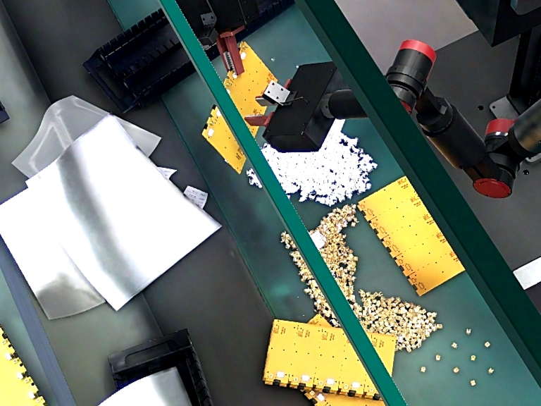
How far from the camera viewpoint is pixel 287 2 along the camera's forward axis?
219.3cm

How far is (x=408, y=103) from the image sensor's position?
5.235 ft

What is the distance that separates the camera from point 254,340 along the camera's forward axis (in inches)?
75.74

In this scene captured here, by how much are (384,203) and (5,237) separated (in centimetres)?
66.7

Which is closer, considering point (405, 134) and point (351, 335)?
point (405, 134)

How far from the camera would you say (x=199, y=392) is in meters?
1.864

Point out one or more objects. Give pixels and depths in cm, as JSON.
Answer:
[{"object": "large white bag", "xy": [104, 215], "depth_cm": 203.4}, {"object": "long black slotted rack", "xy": [141, 72], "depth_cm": 216.0}]

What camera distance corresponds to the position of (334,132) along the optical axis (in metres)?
2.078

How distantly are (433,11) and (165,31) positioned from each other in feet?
3.641

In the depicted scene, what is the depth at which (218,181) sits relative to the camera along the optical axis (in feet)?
6.741

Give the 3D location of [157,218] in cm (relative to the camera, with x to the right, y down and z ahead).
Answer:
(-20.0, 2.8, 203.2)

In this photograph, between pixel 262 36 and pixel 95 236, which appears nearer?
pixel 95 236

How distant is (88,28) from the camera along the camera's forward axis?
2.232 m

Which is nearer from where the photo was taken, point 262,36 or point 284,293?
point 284,293

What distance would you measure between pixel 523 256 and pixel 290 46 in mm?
689

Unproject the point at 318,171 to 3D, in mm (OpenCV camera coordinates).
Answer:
(84, -56, 2037)

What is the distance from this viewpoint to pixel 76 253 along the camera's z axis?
1987mm

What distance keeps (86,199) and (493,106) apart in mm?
1001
